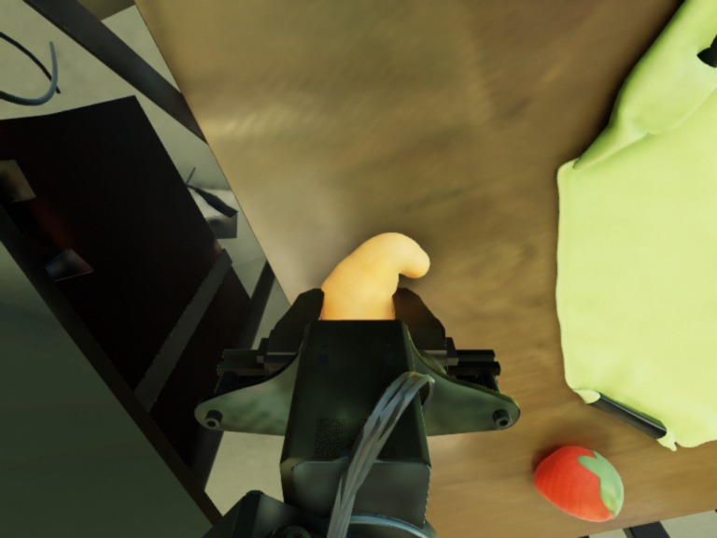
1. Along the viewing direction, how far away is the toy croissant at (370, 271)? (in inches) Just the number.
6.7
2. What's the z-distance of the red toy strawberry at (596, 488) from the camera? (in inches) Just the number.
8.8
3. Determine whether the spot at (453, 515) or the spot at (416, 74) is closer to the camera.
spot at (416, 74)
4. I need to know: is the spot at (435, 127) over 10 inches from the camera?
no
5. Depth of the spot at (532, 176) from the viewer? (in inches) Just the number.
6.9
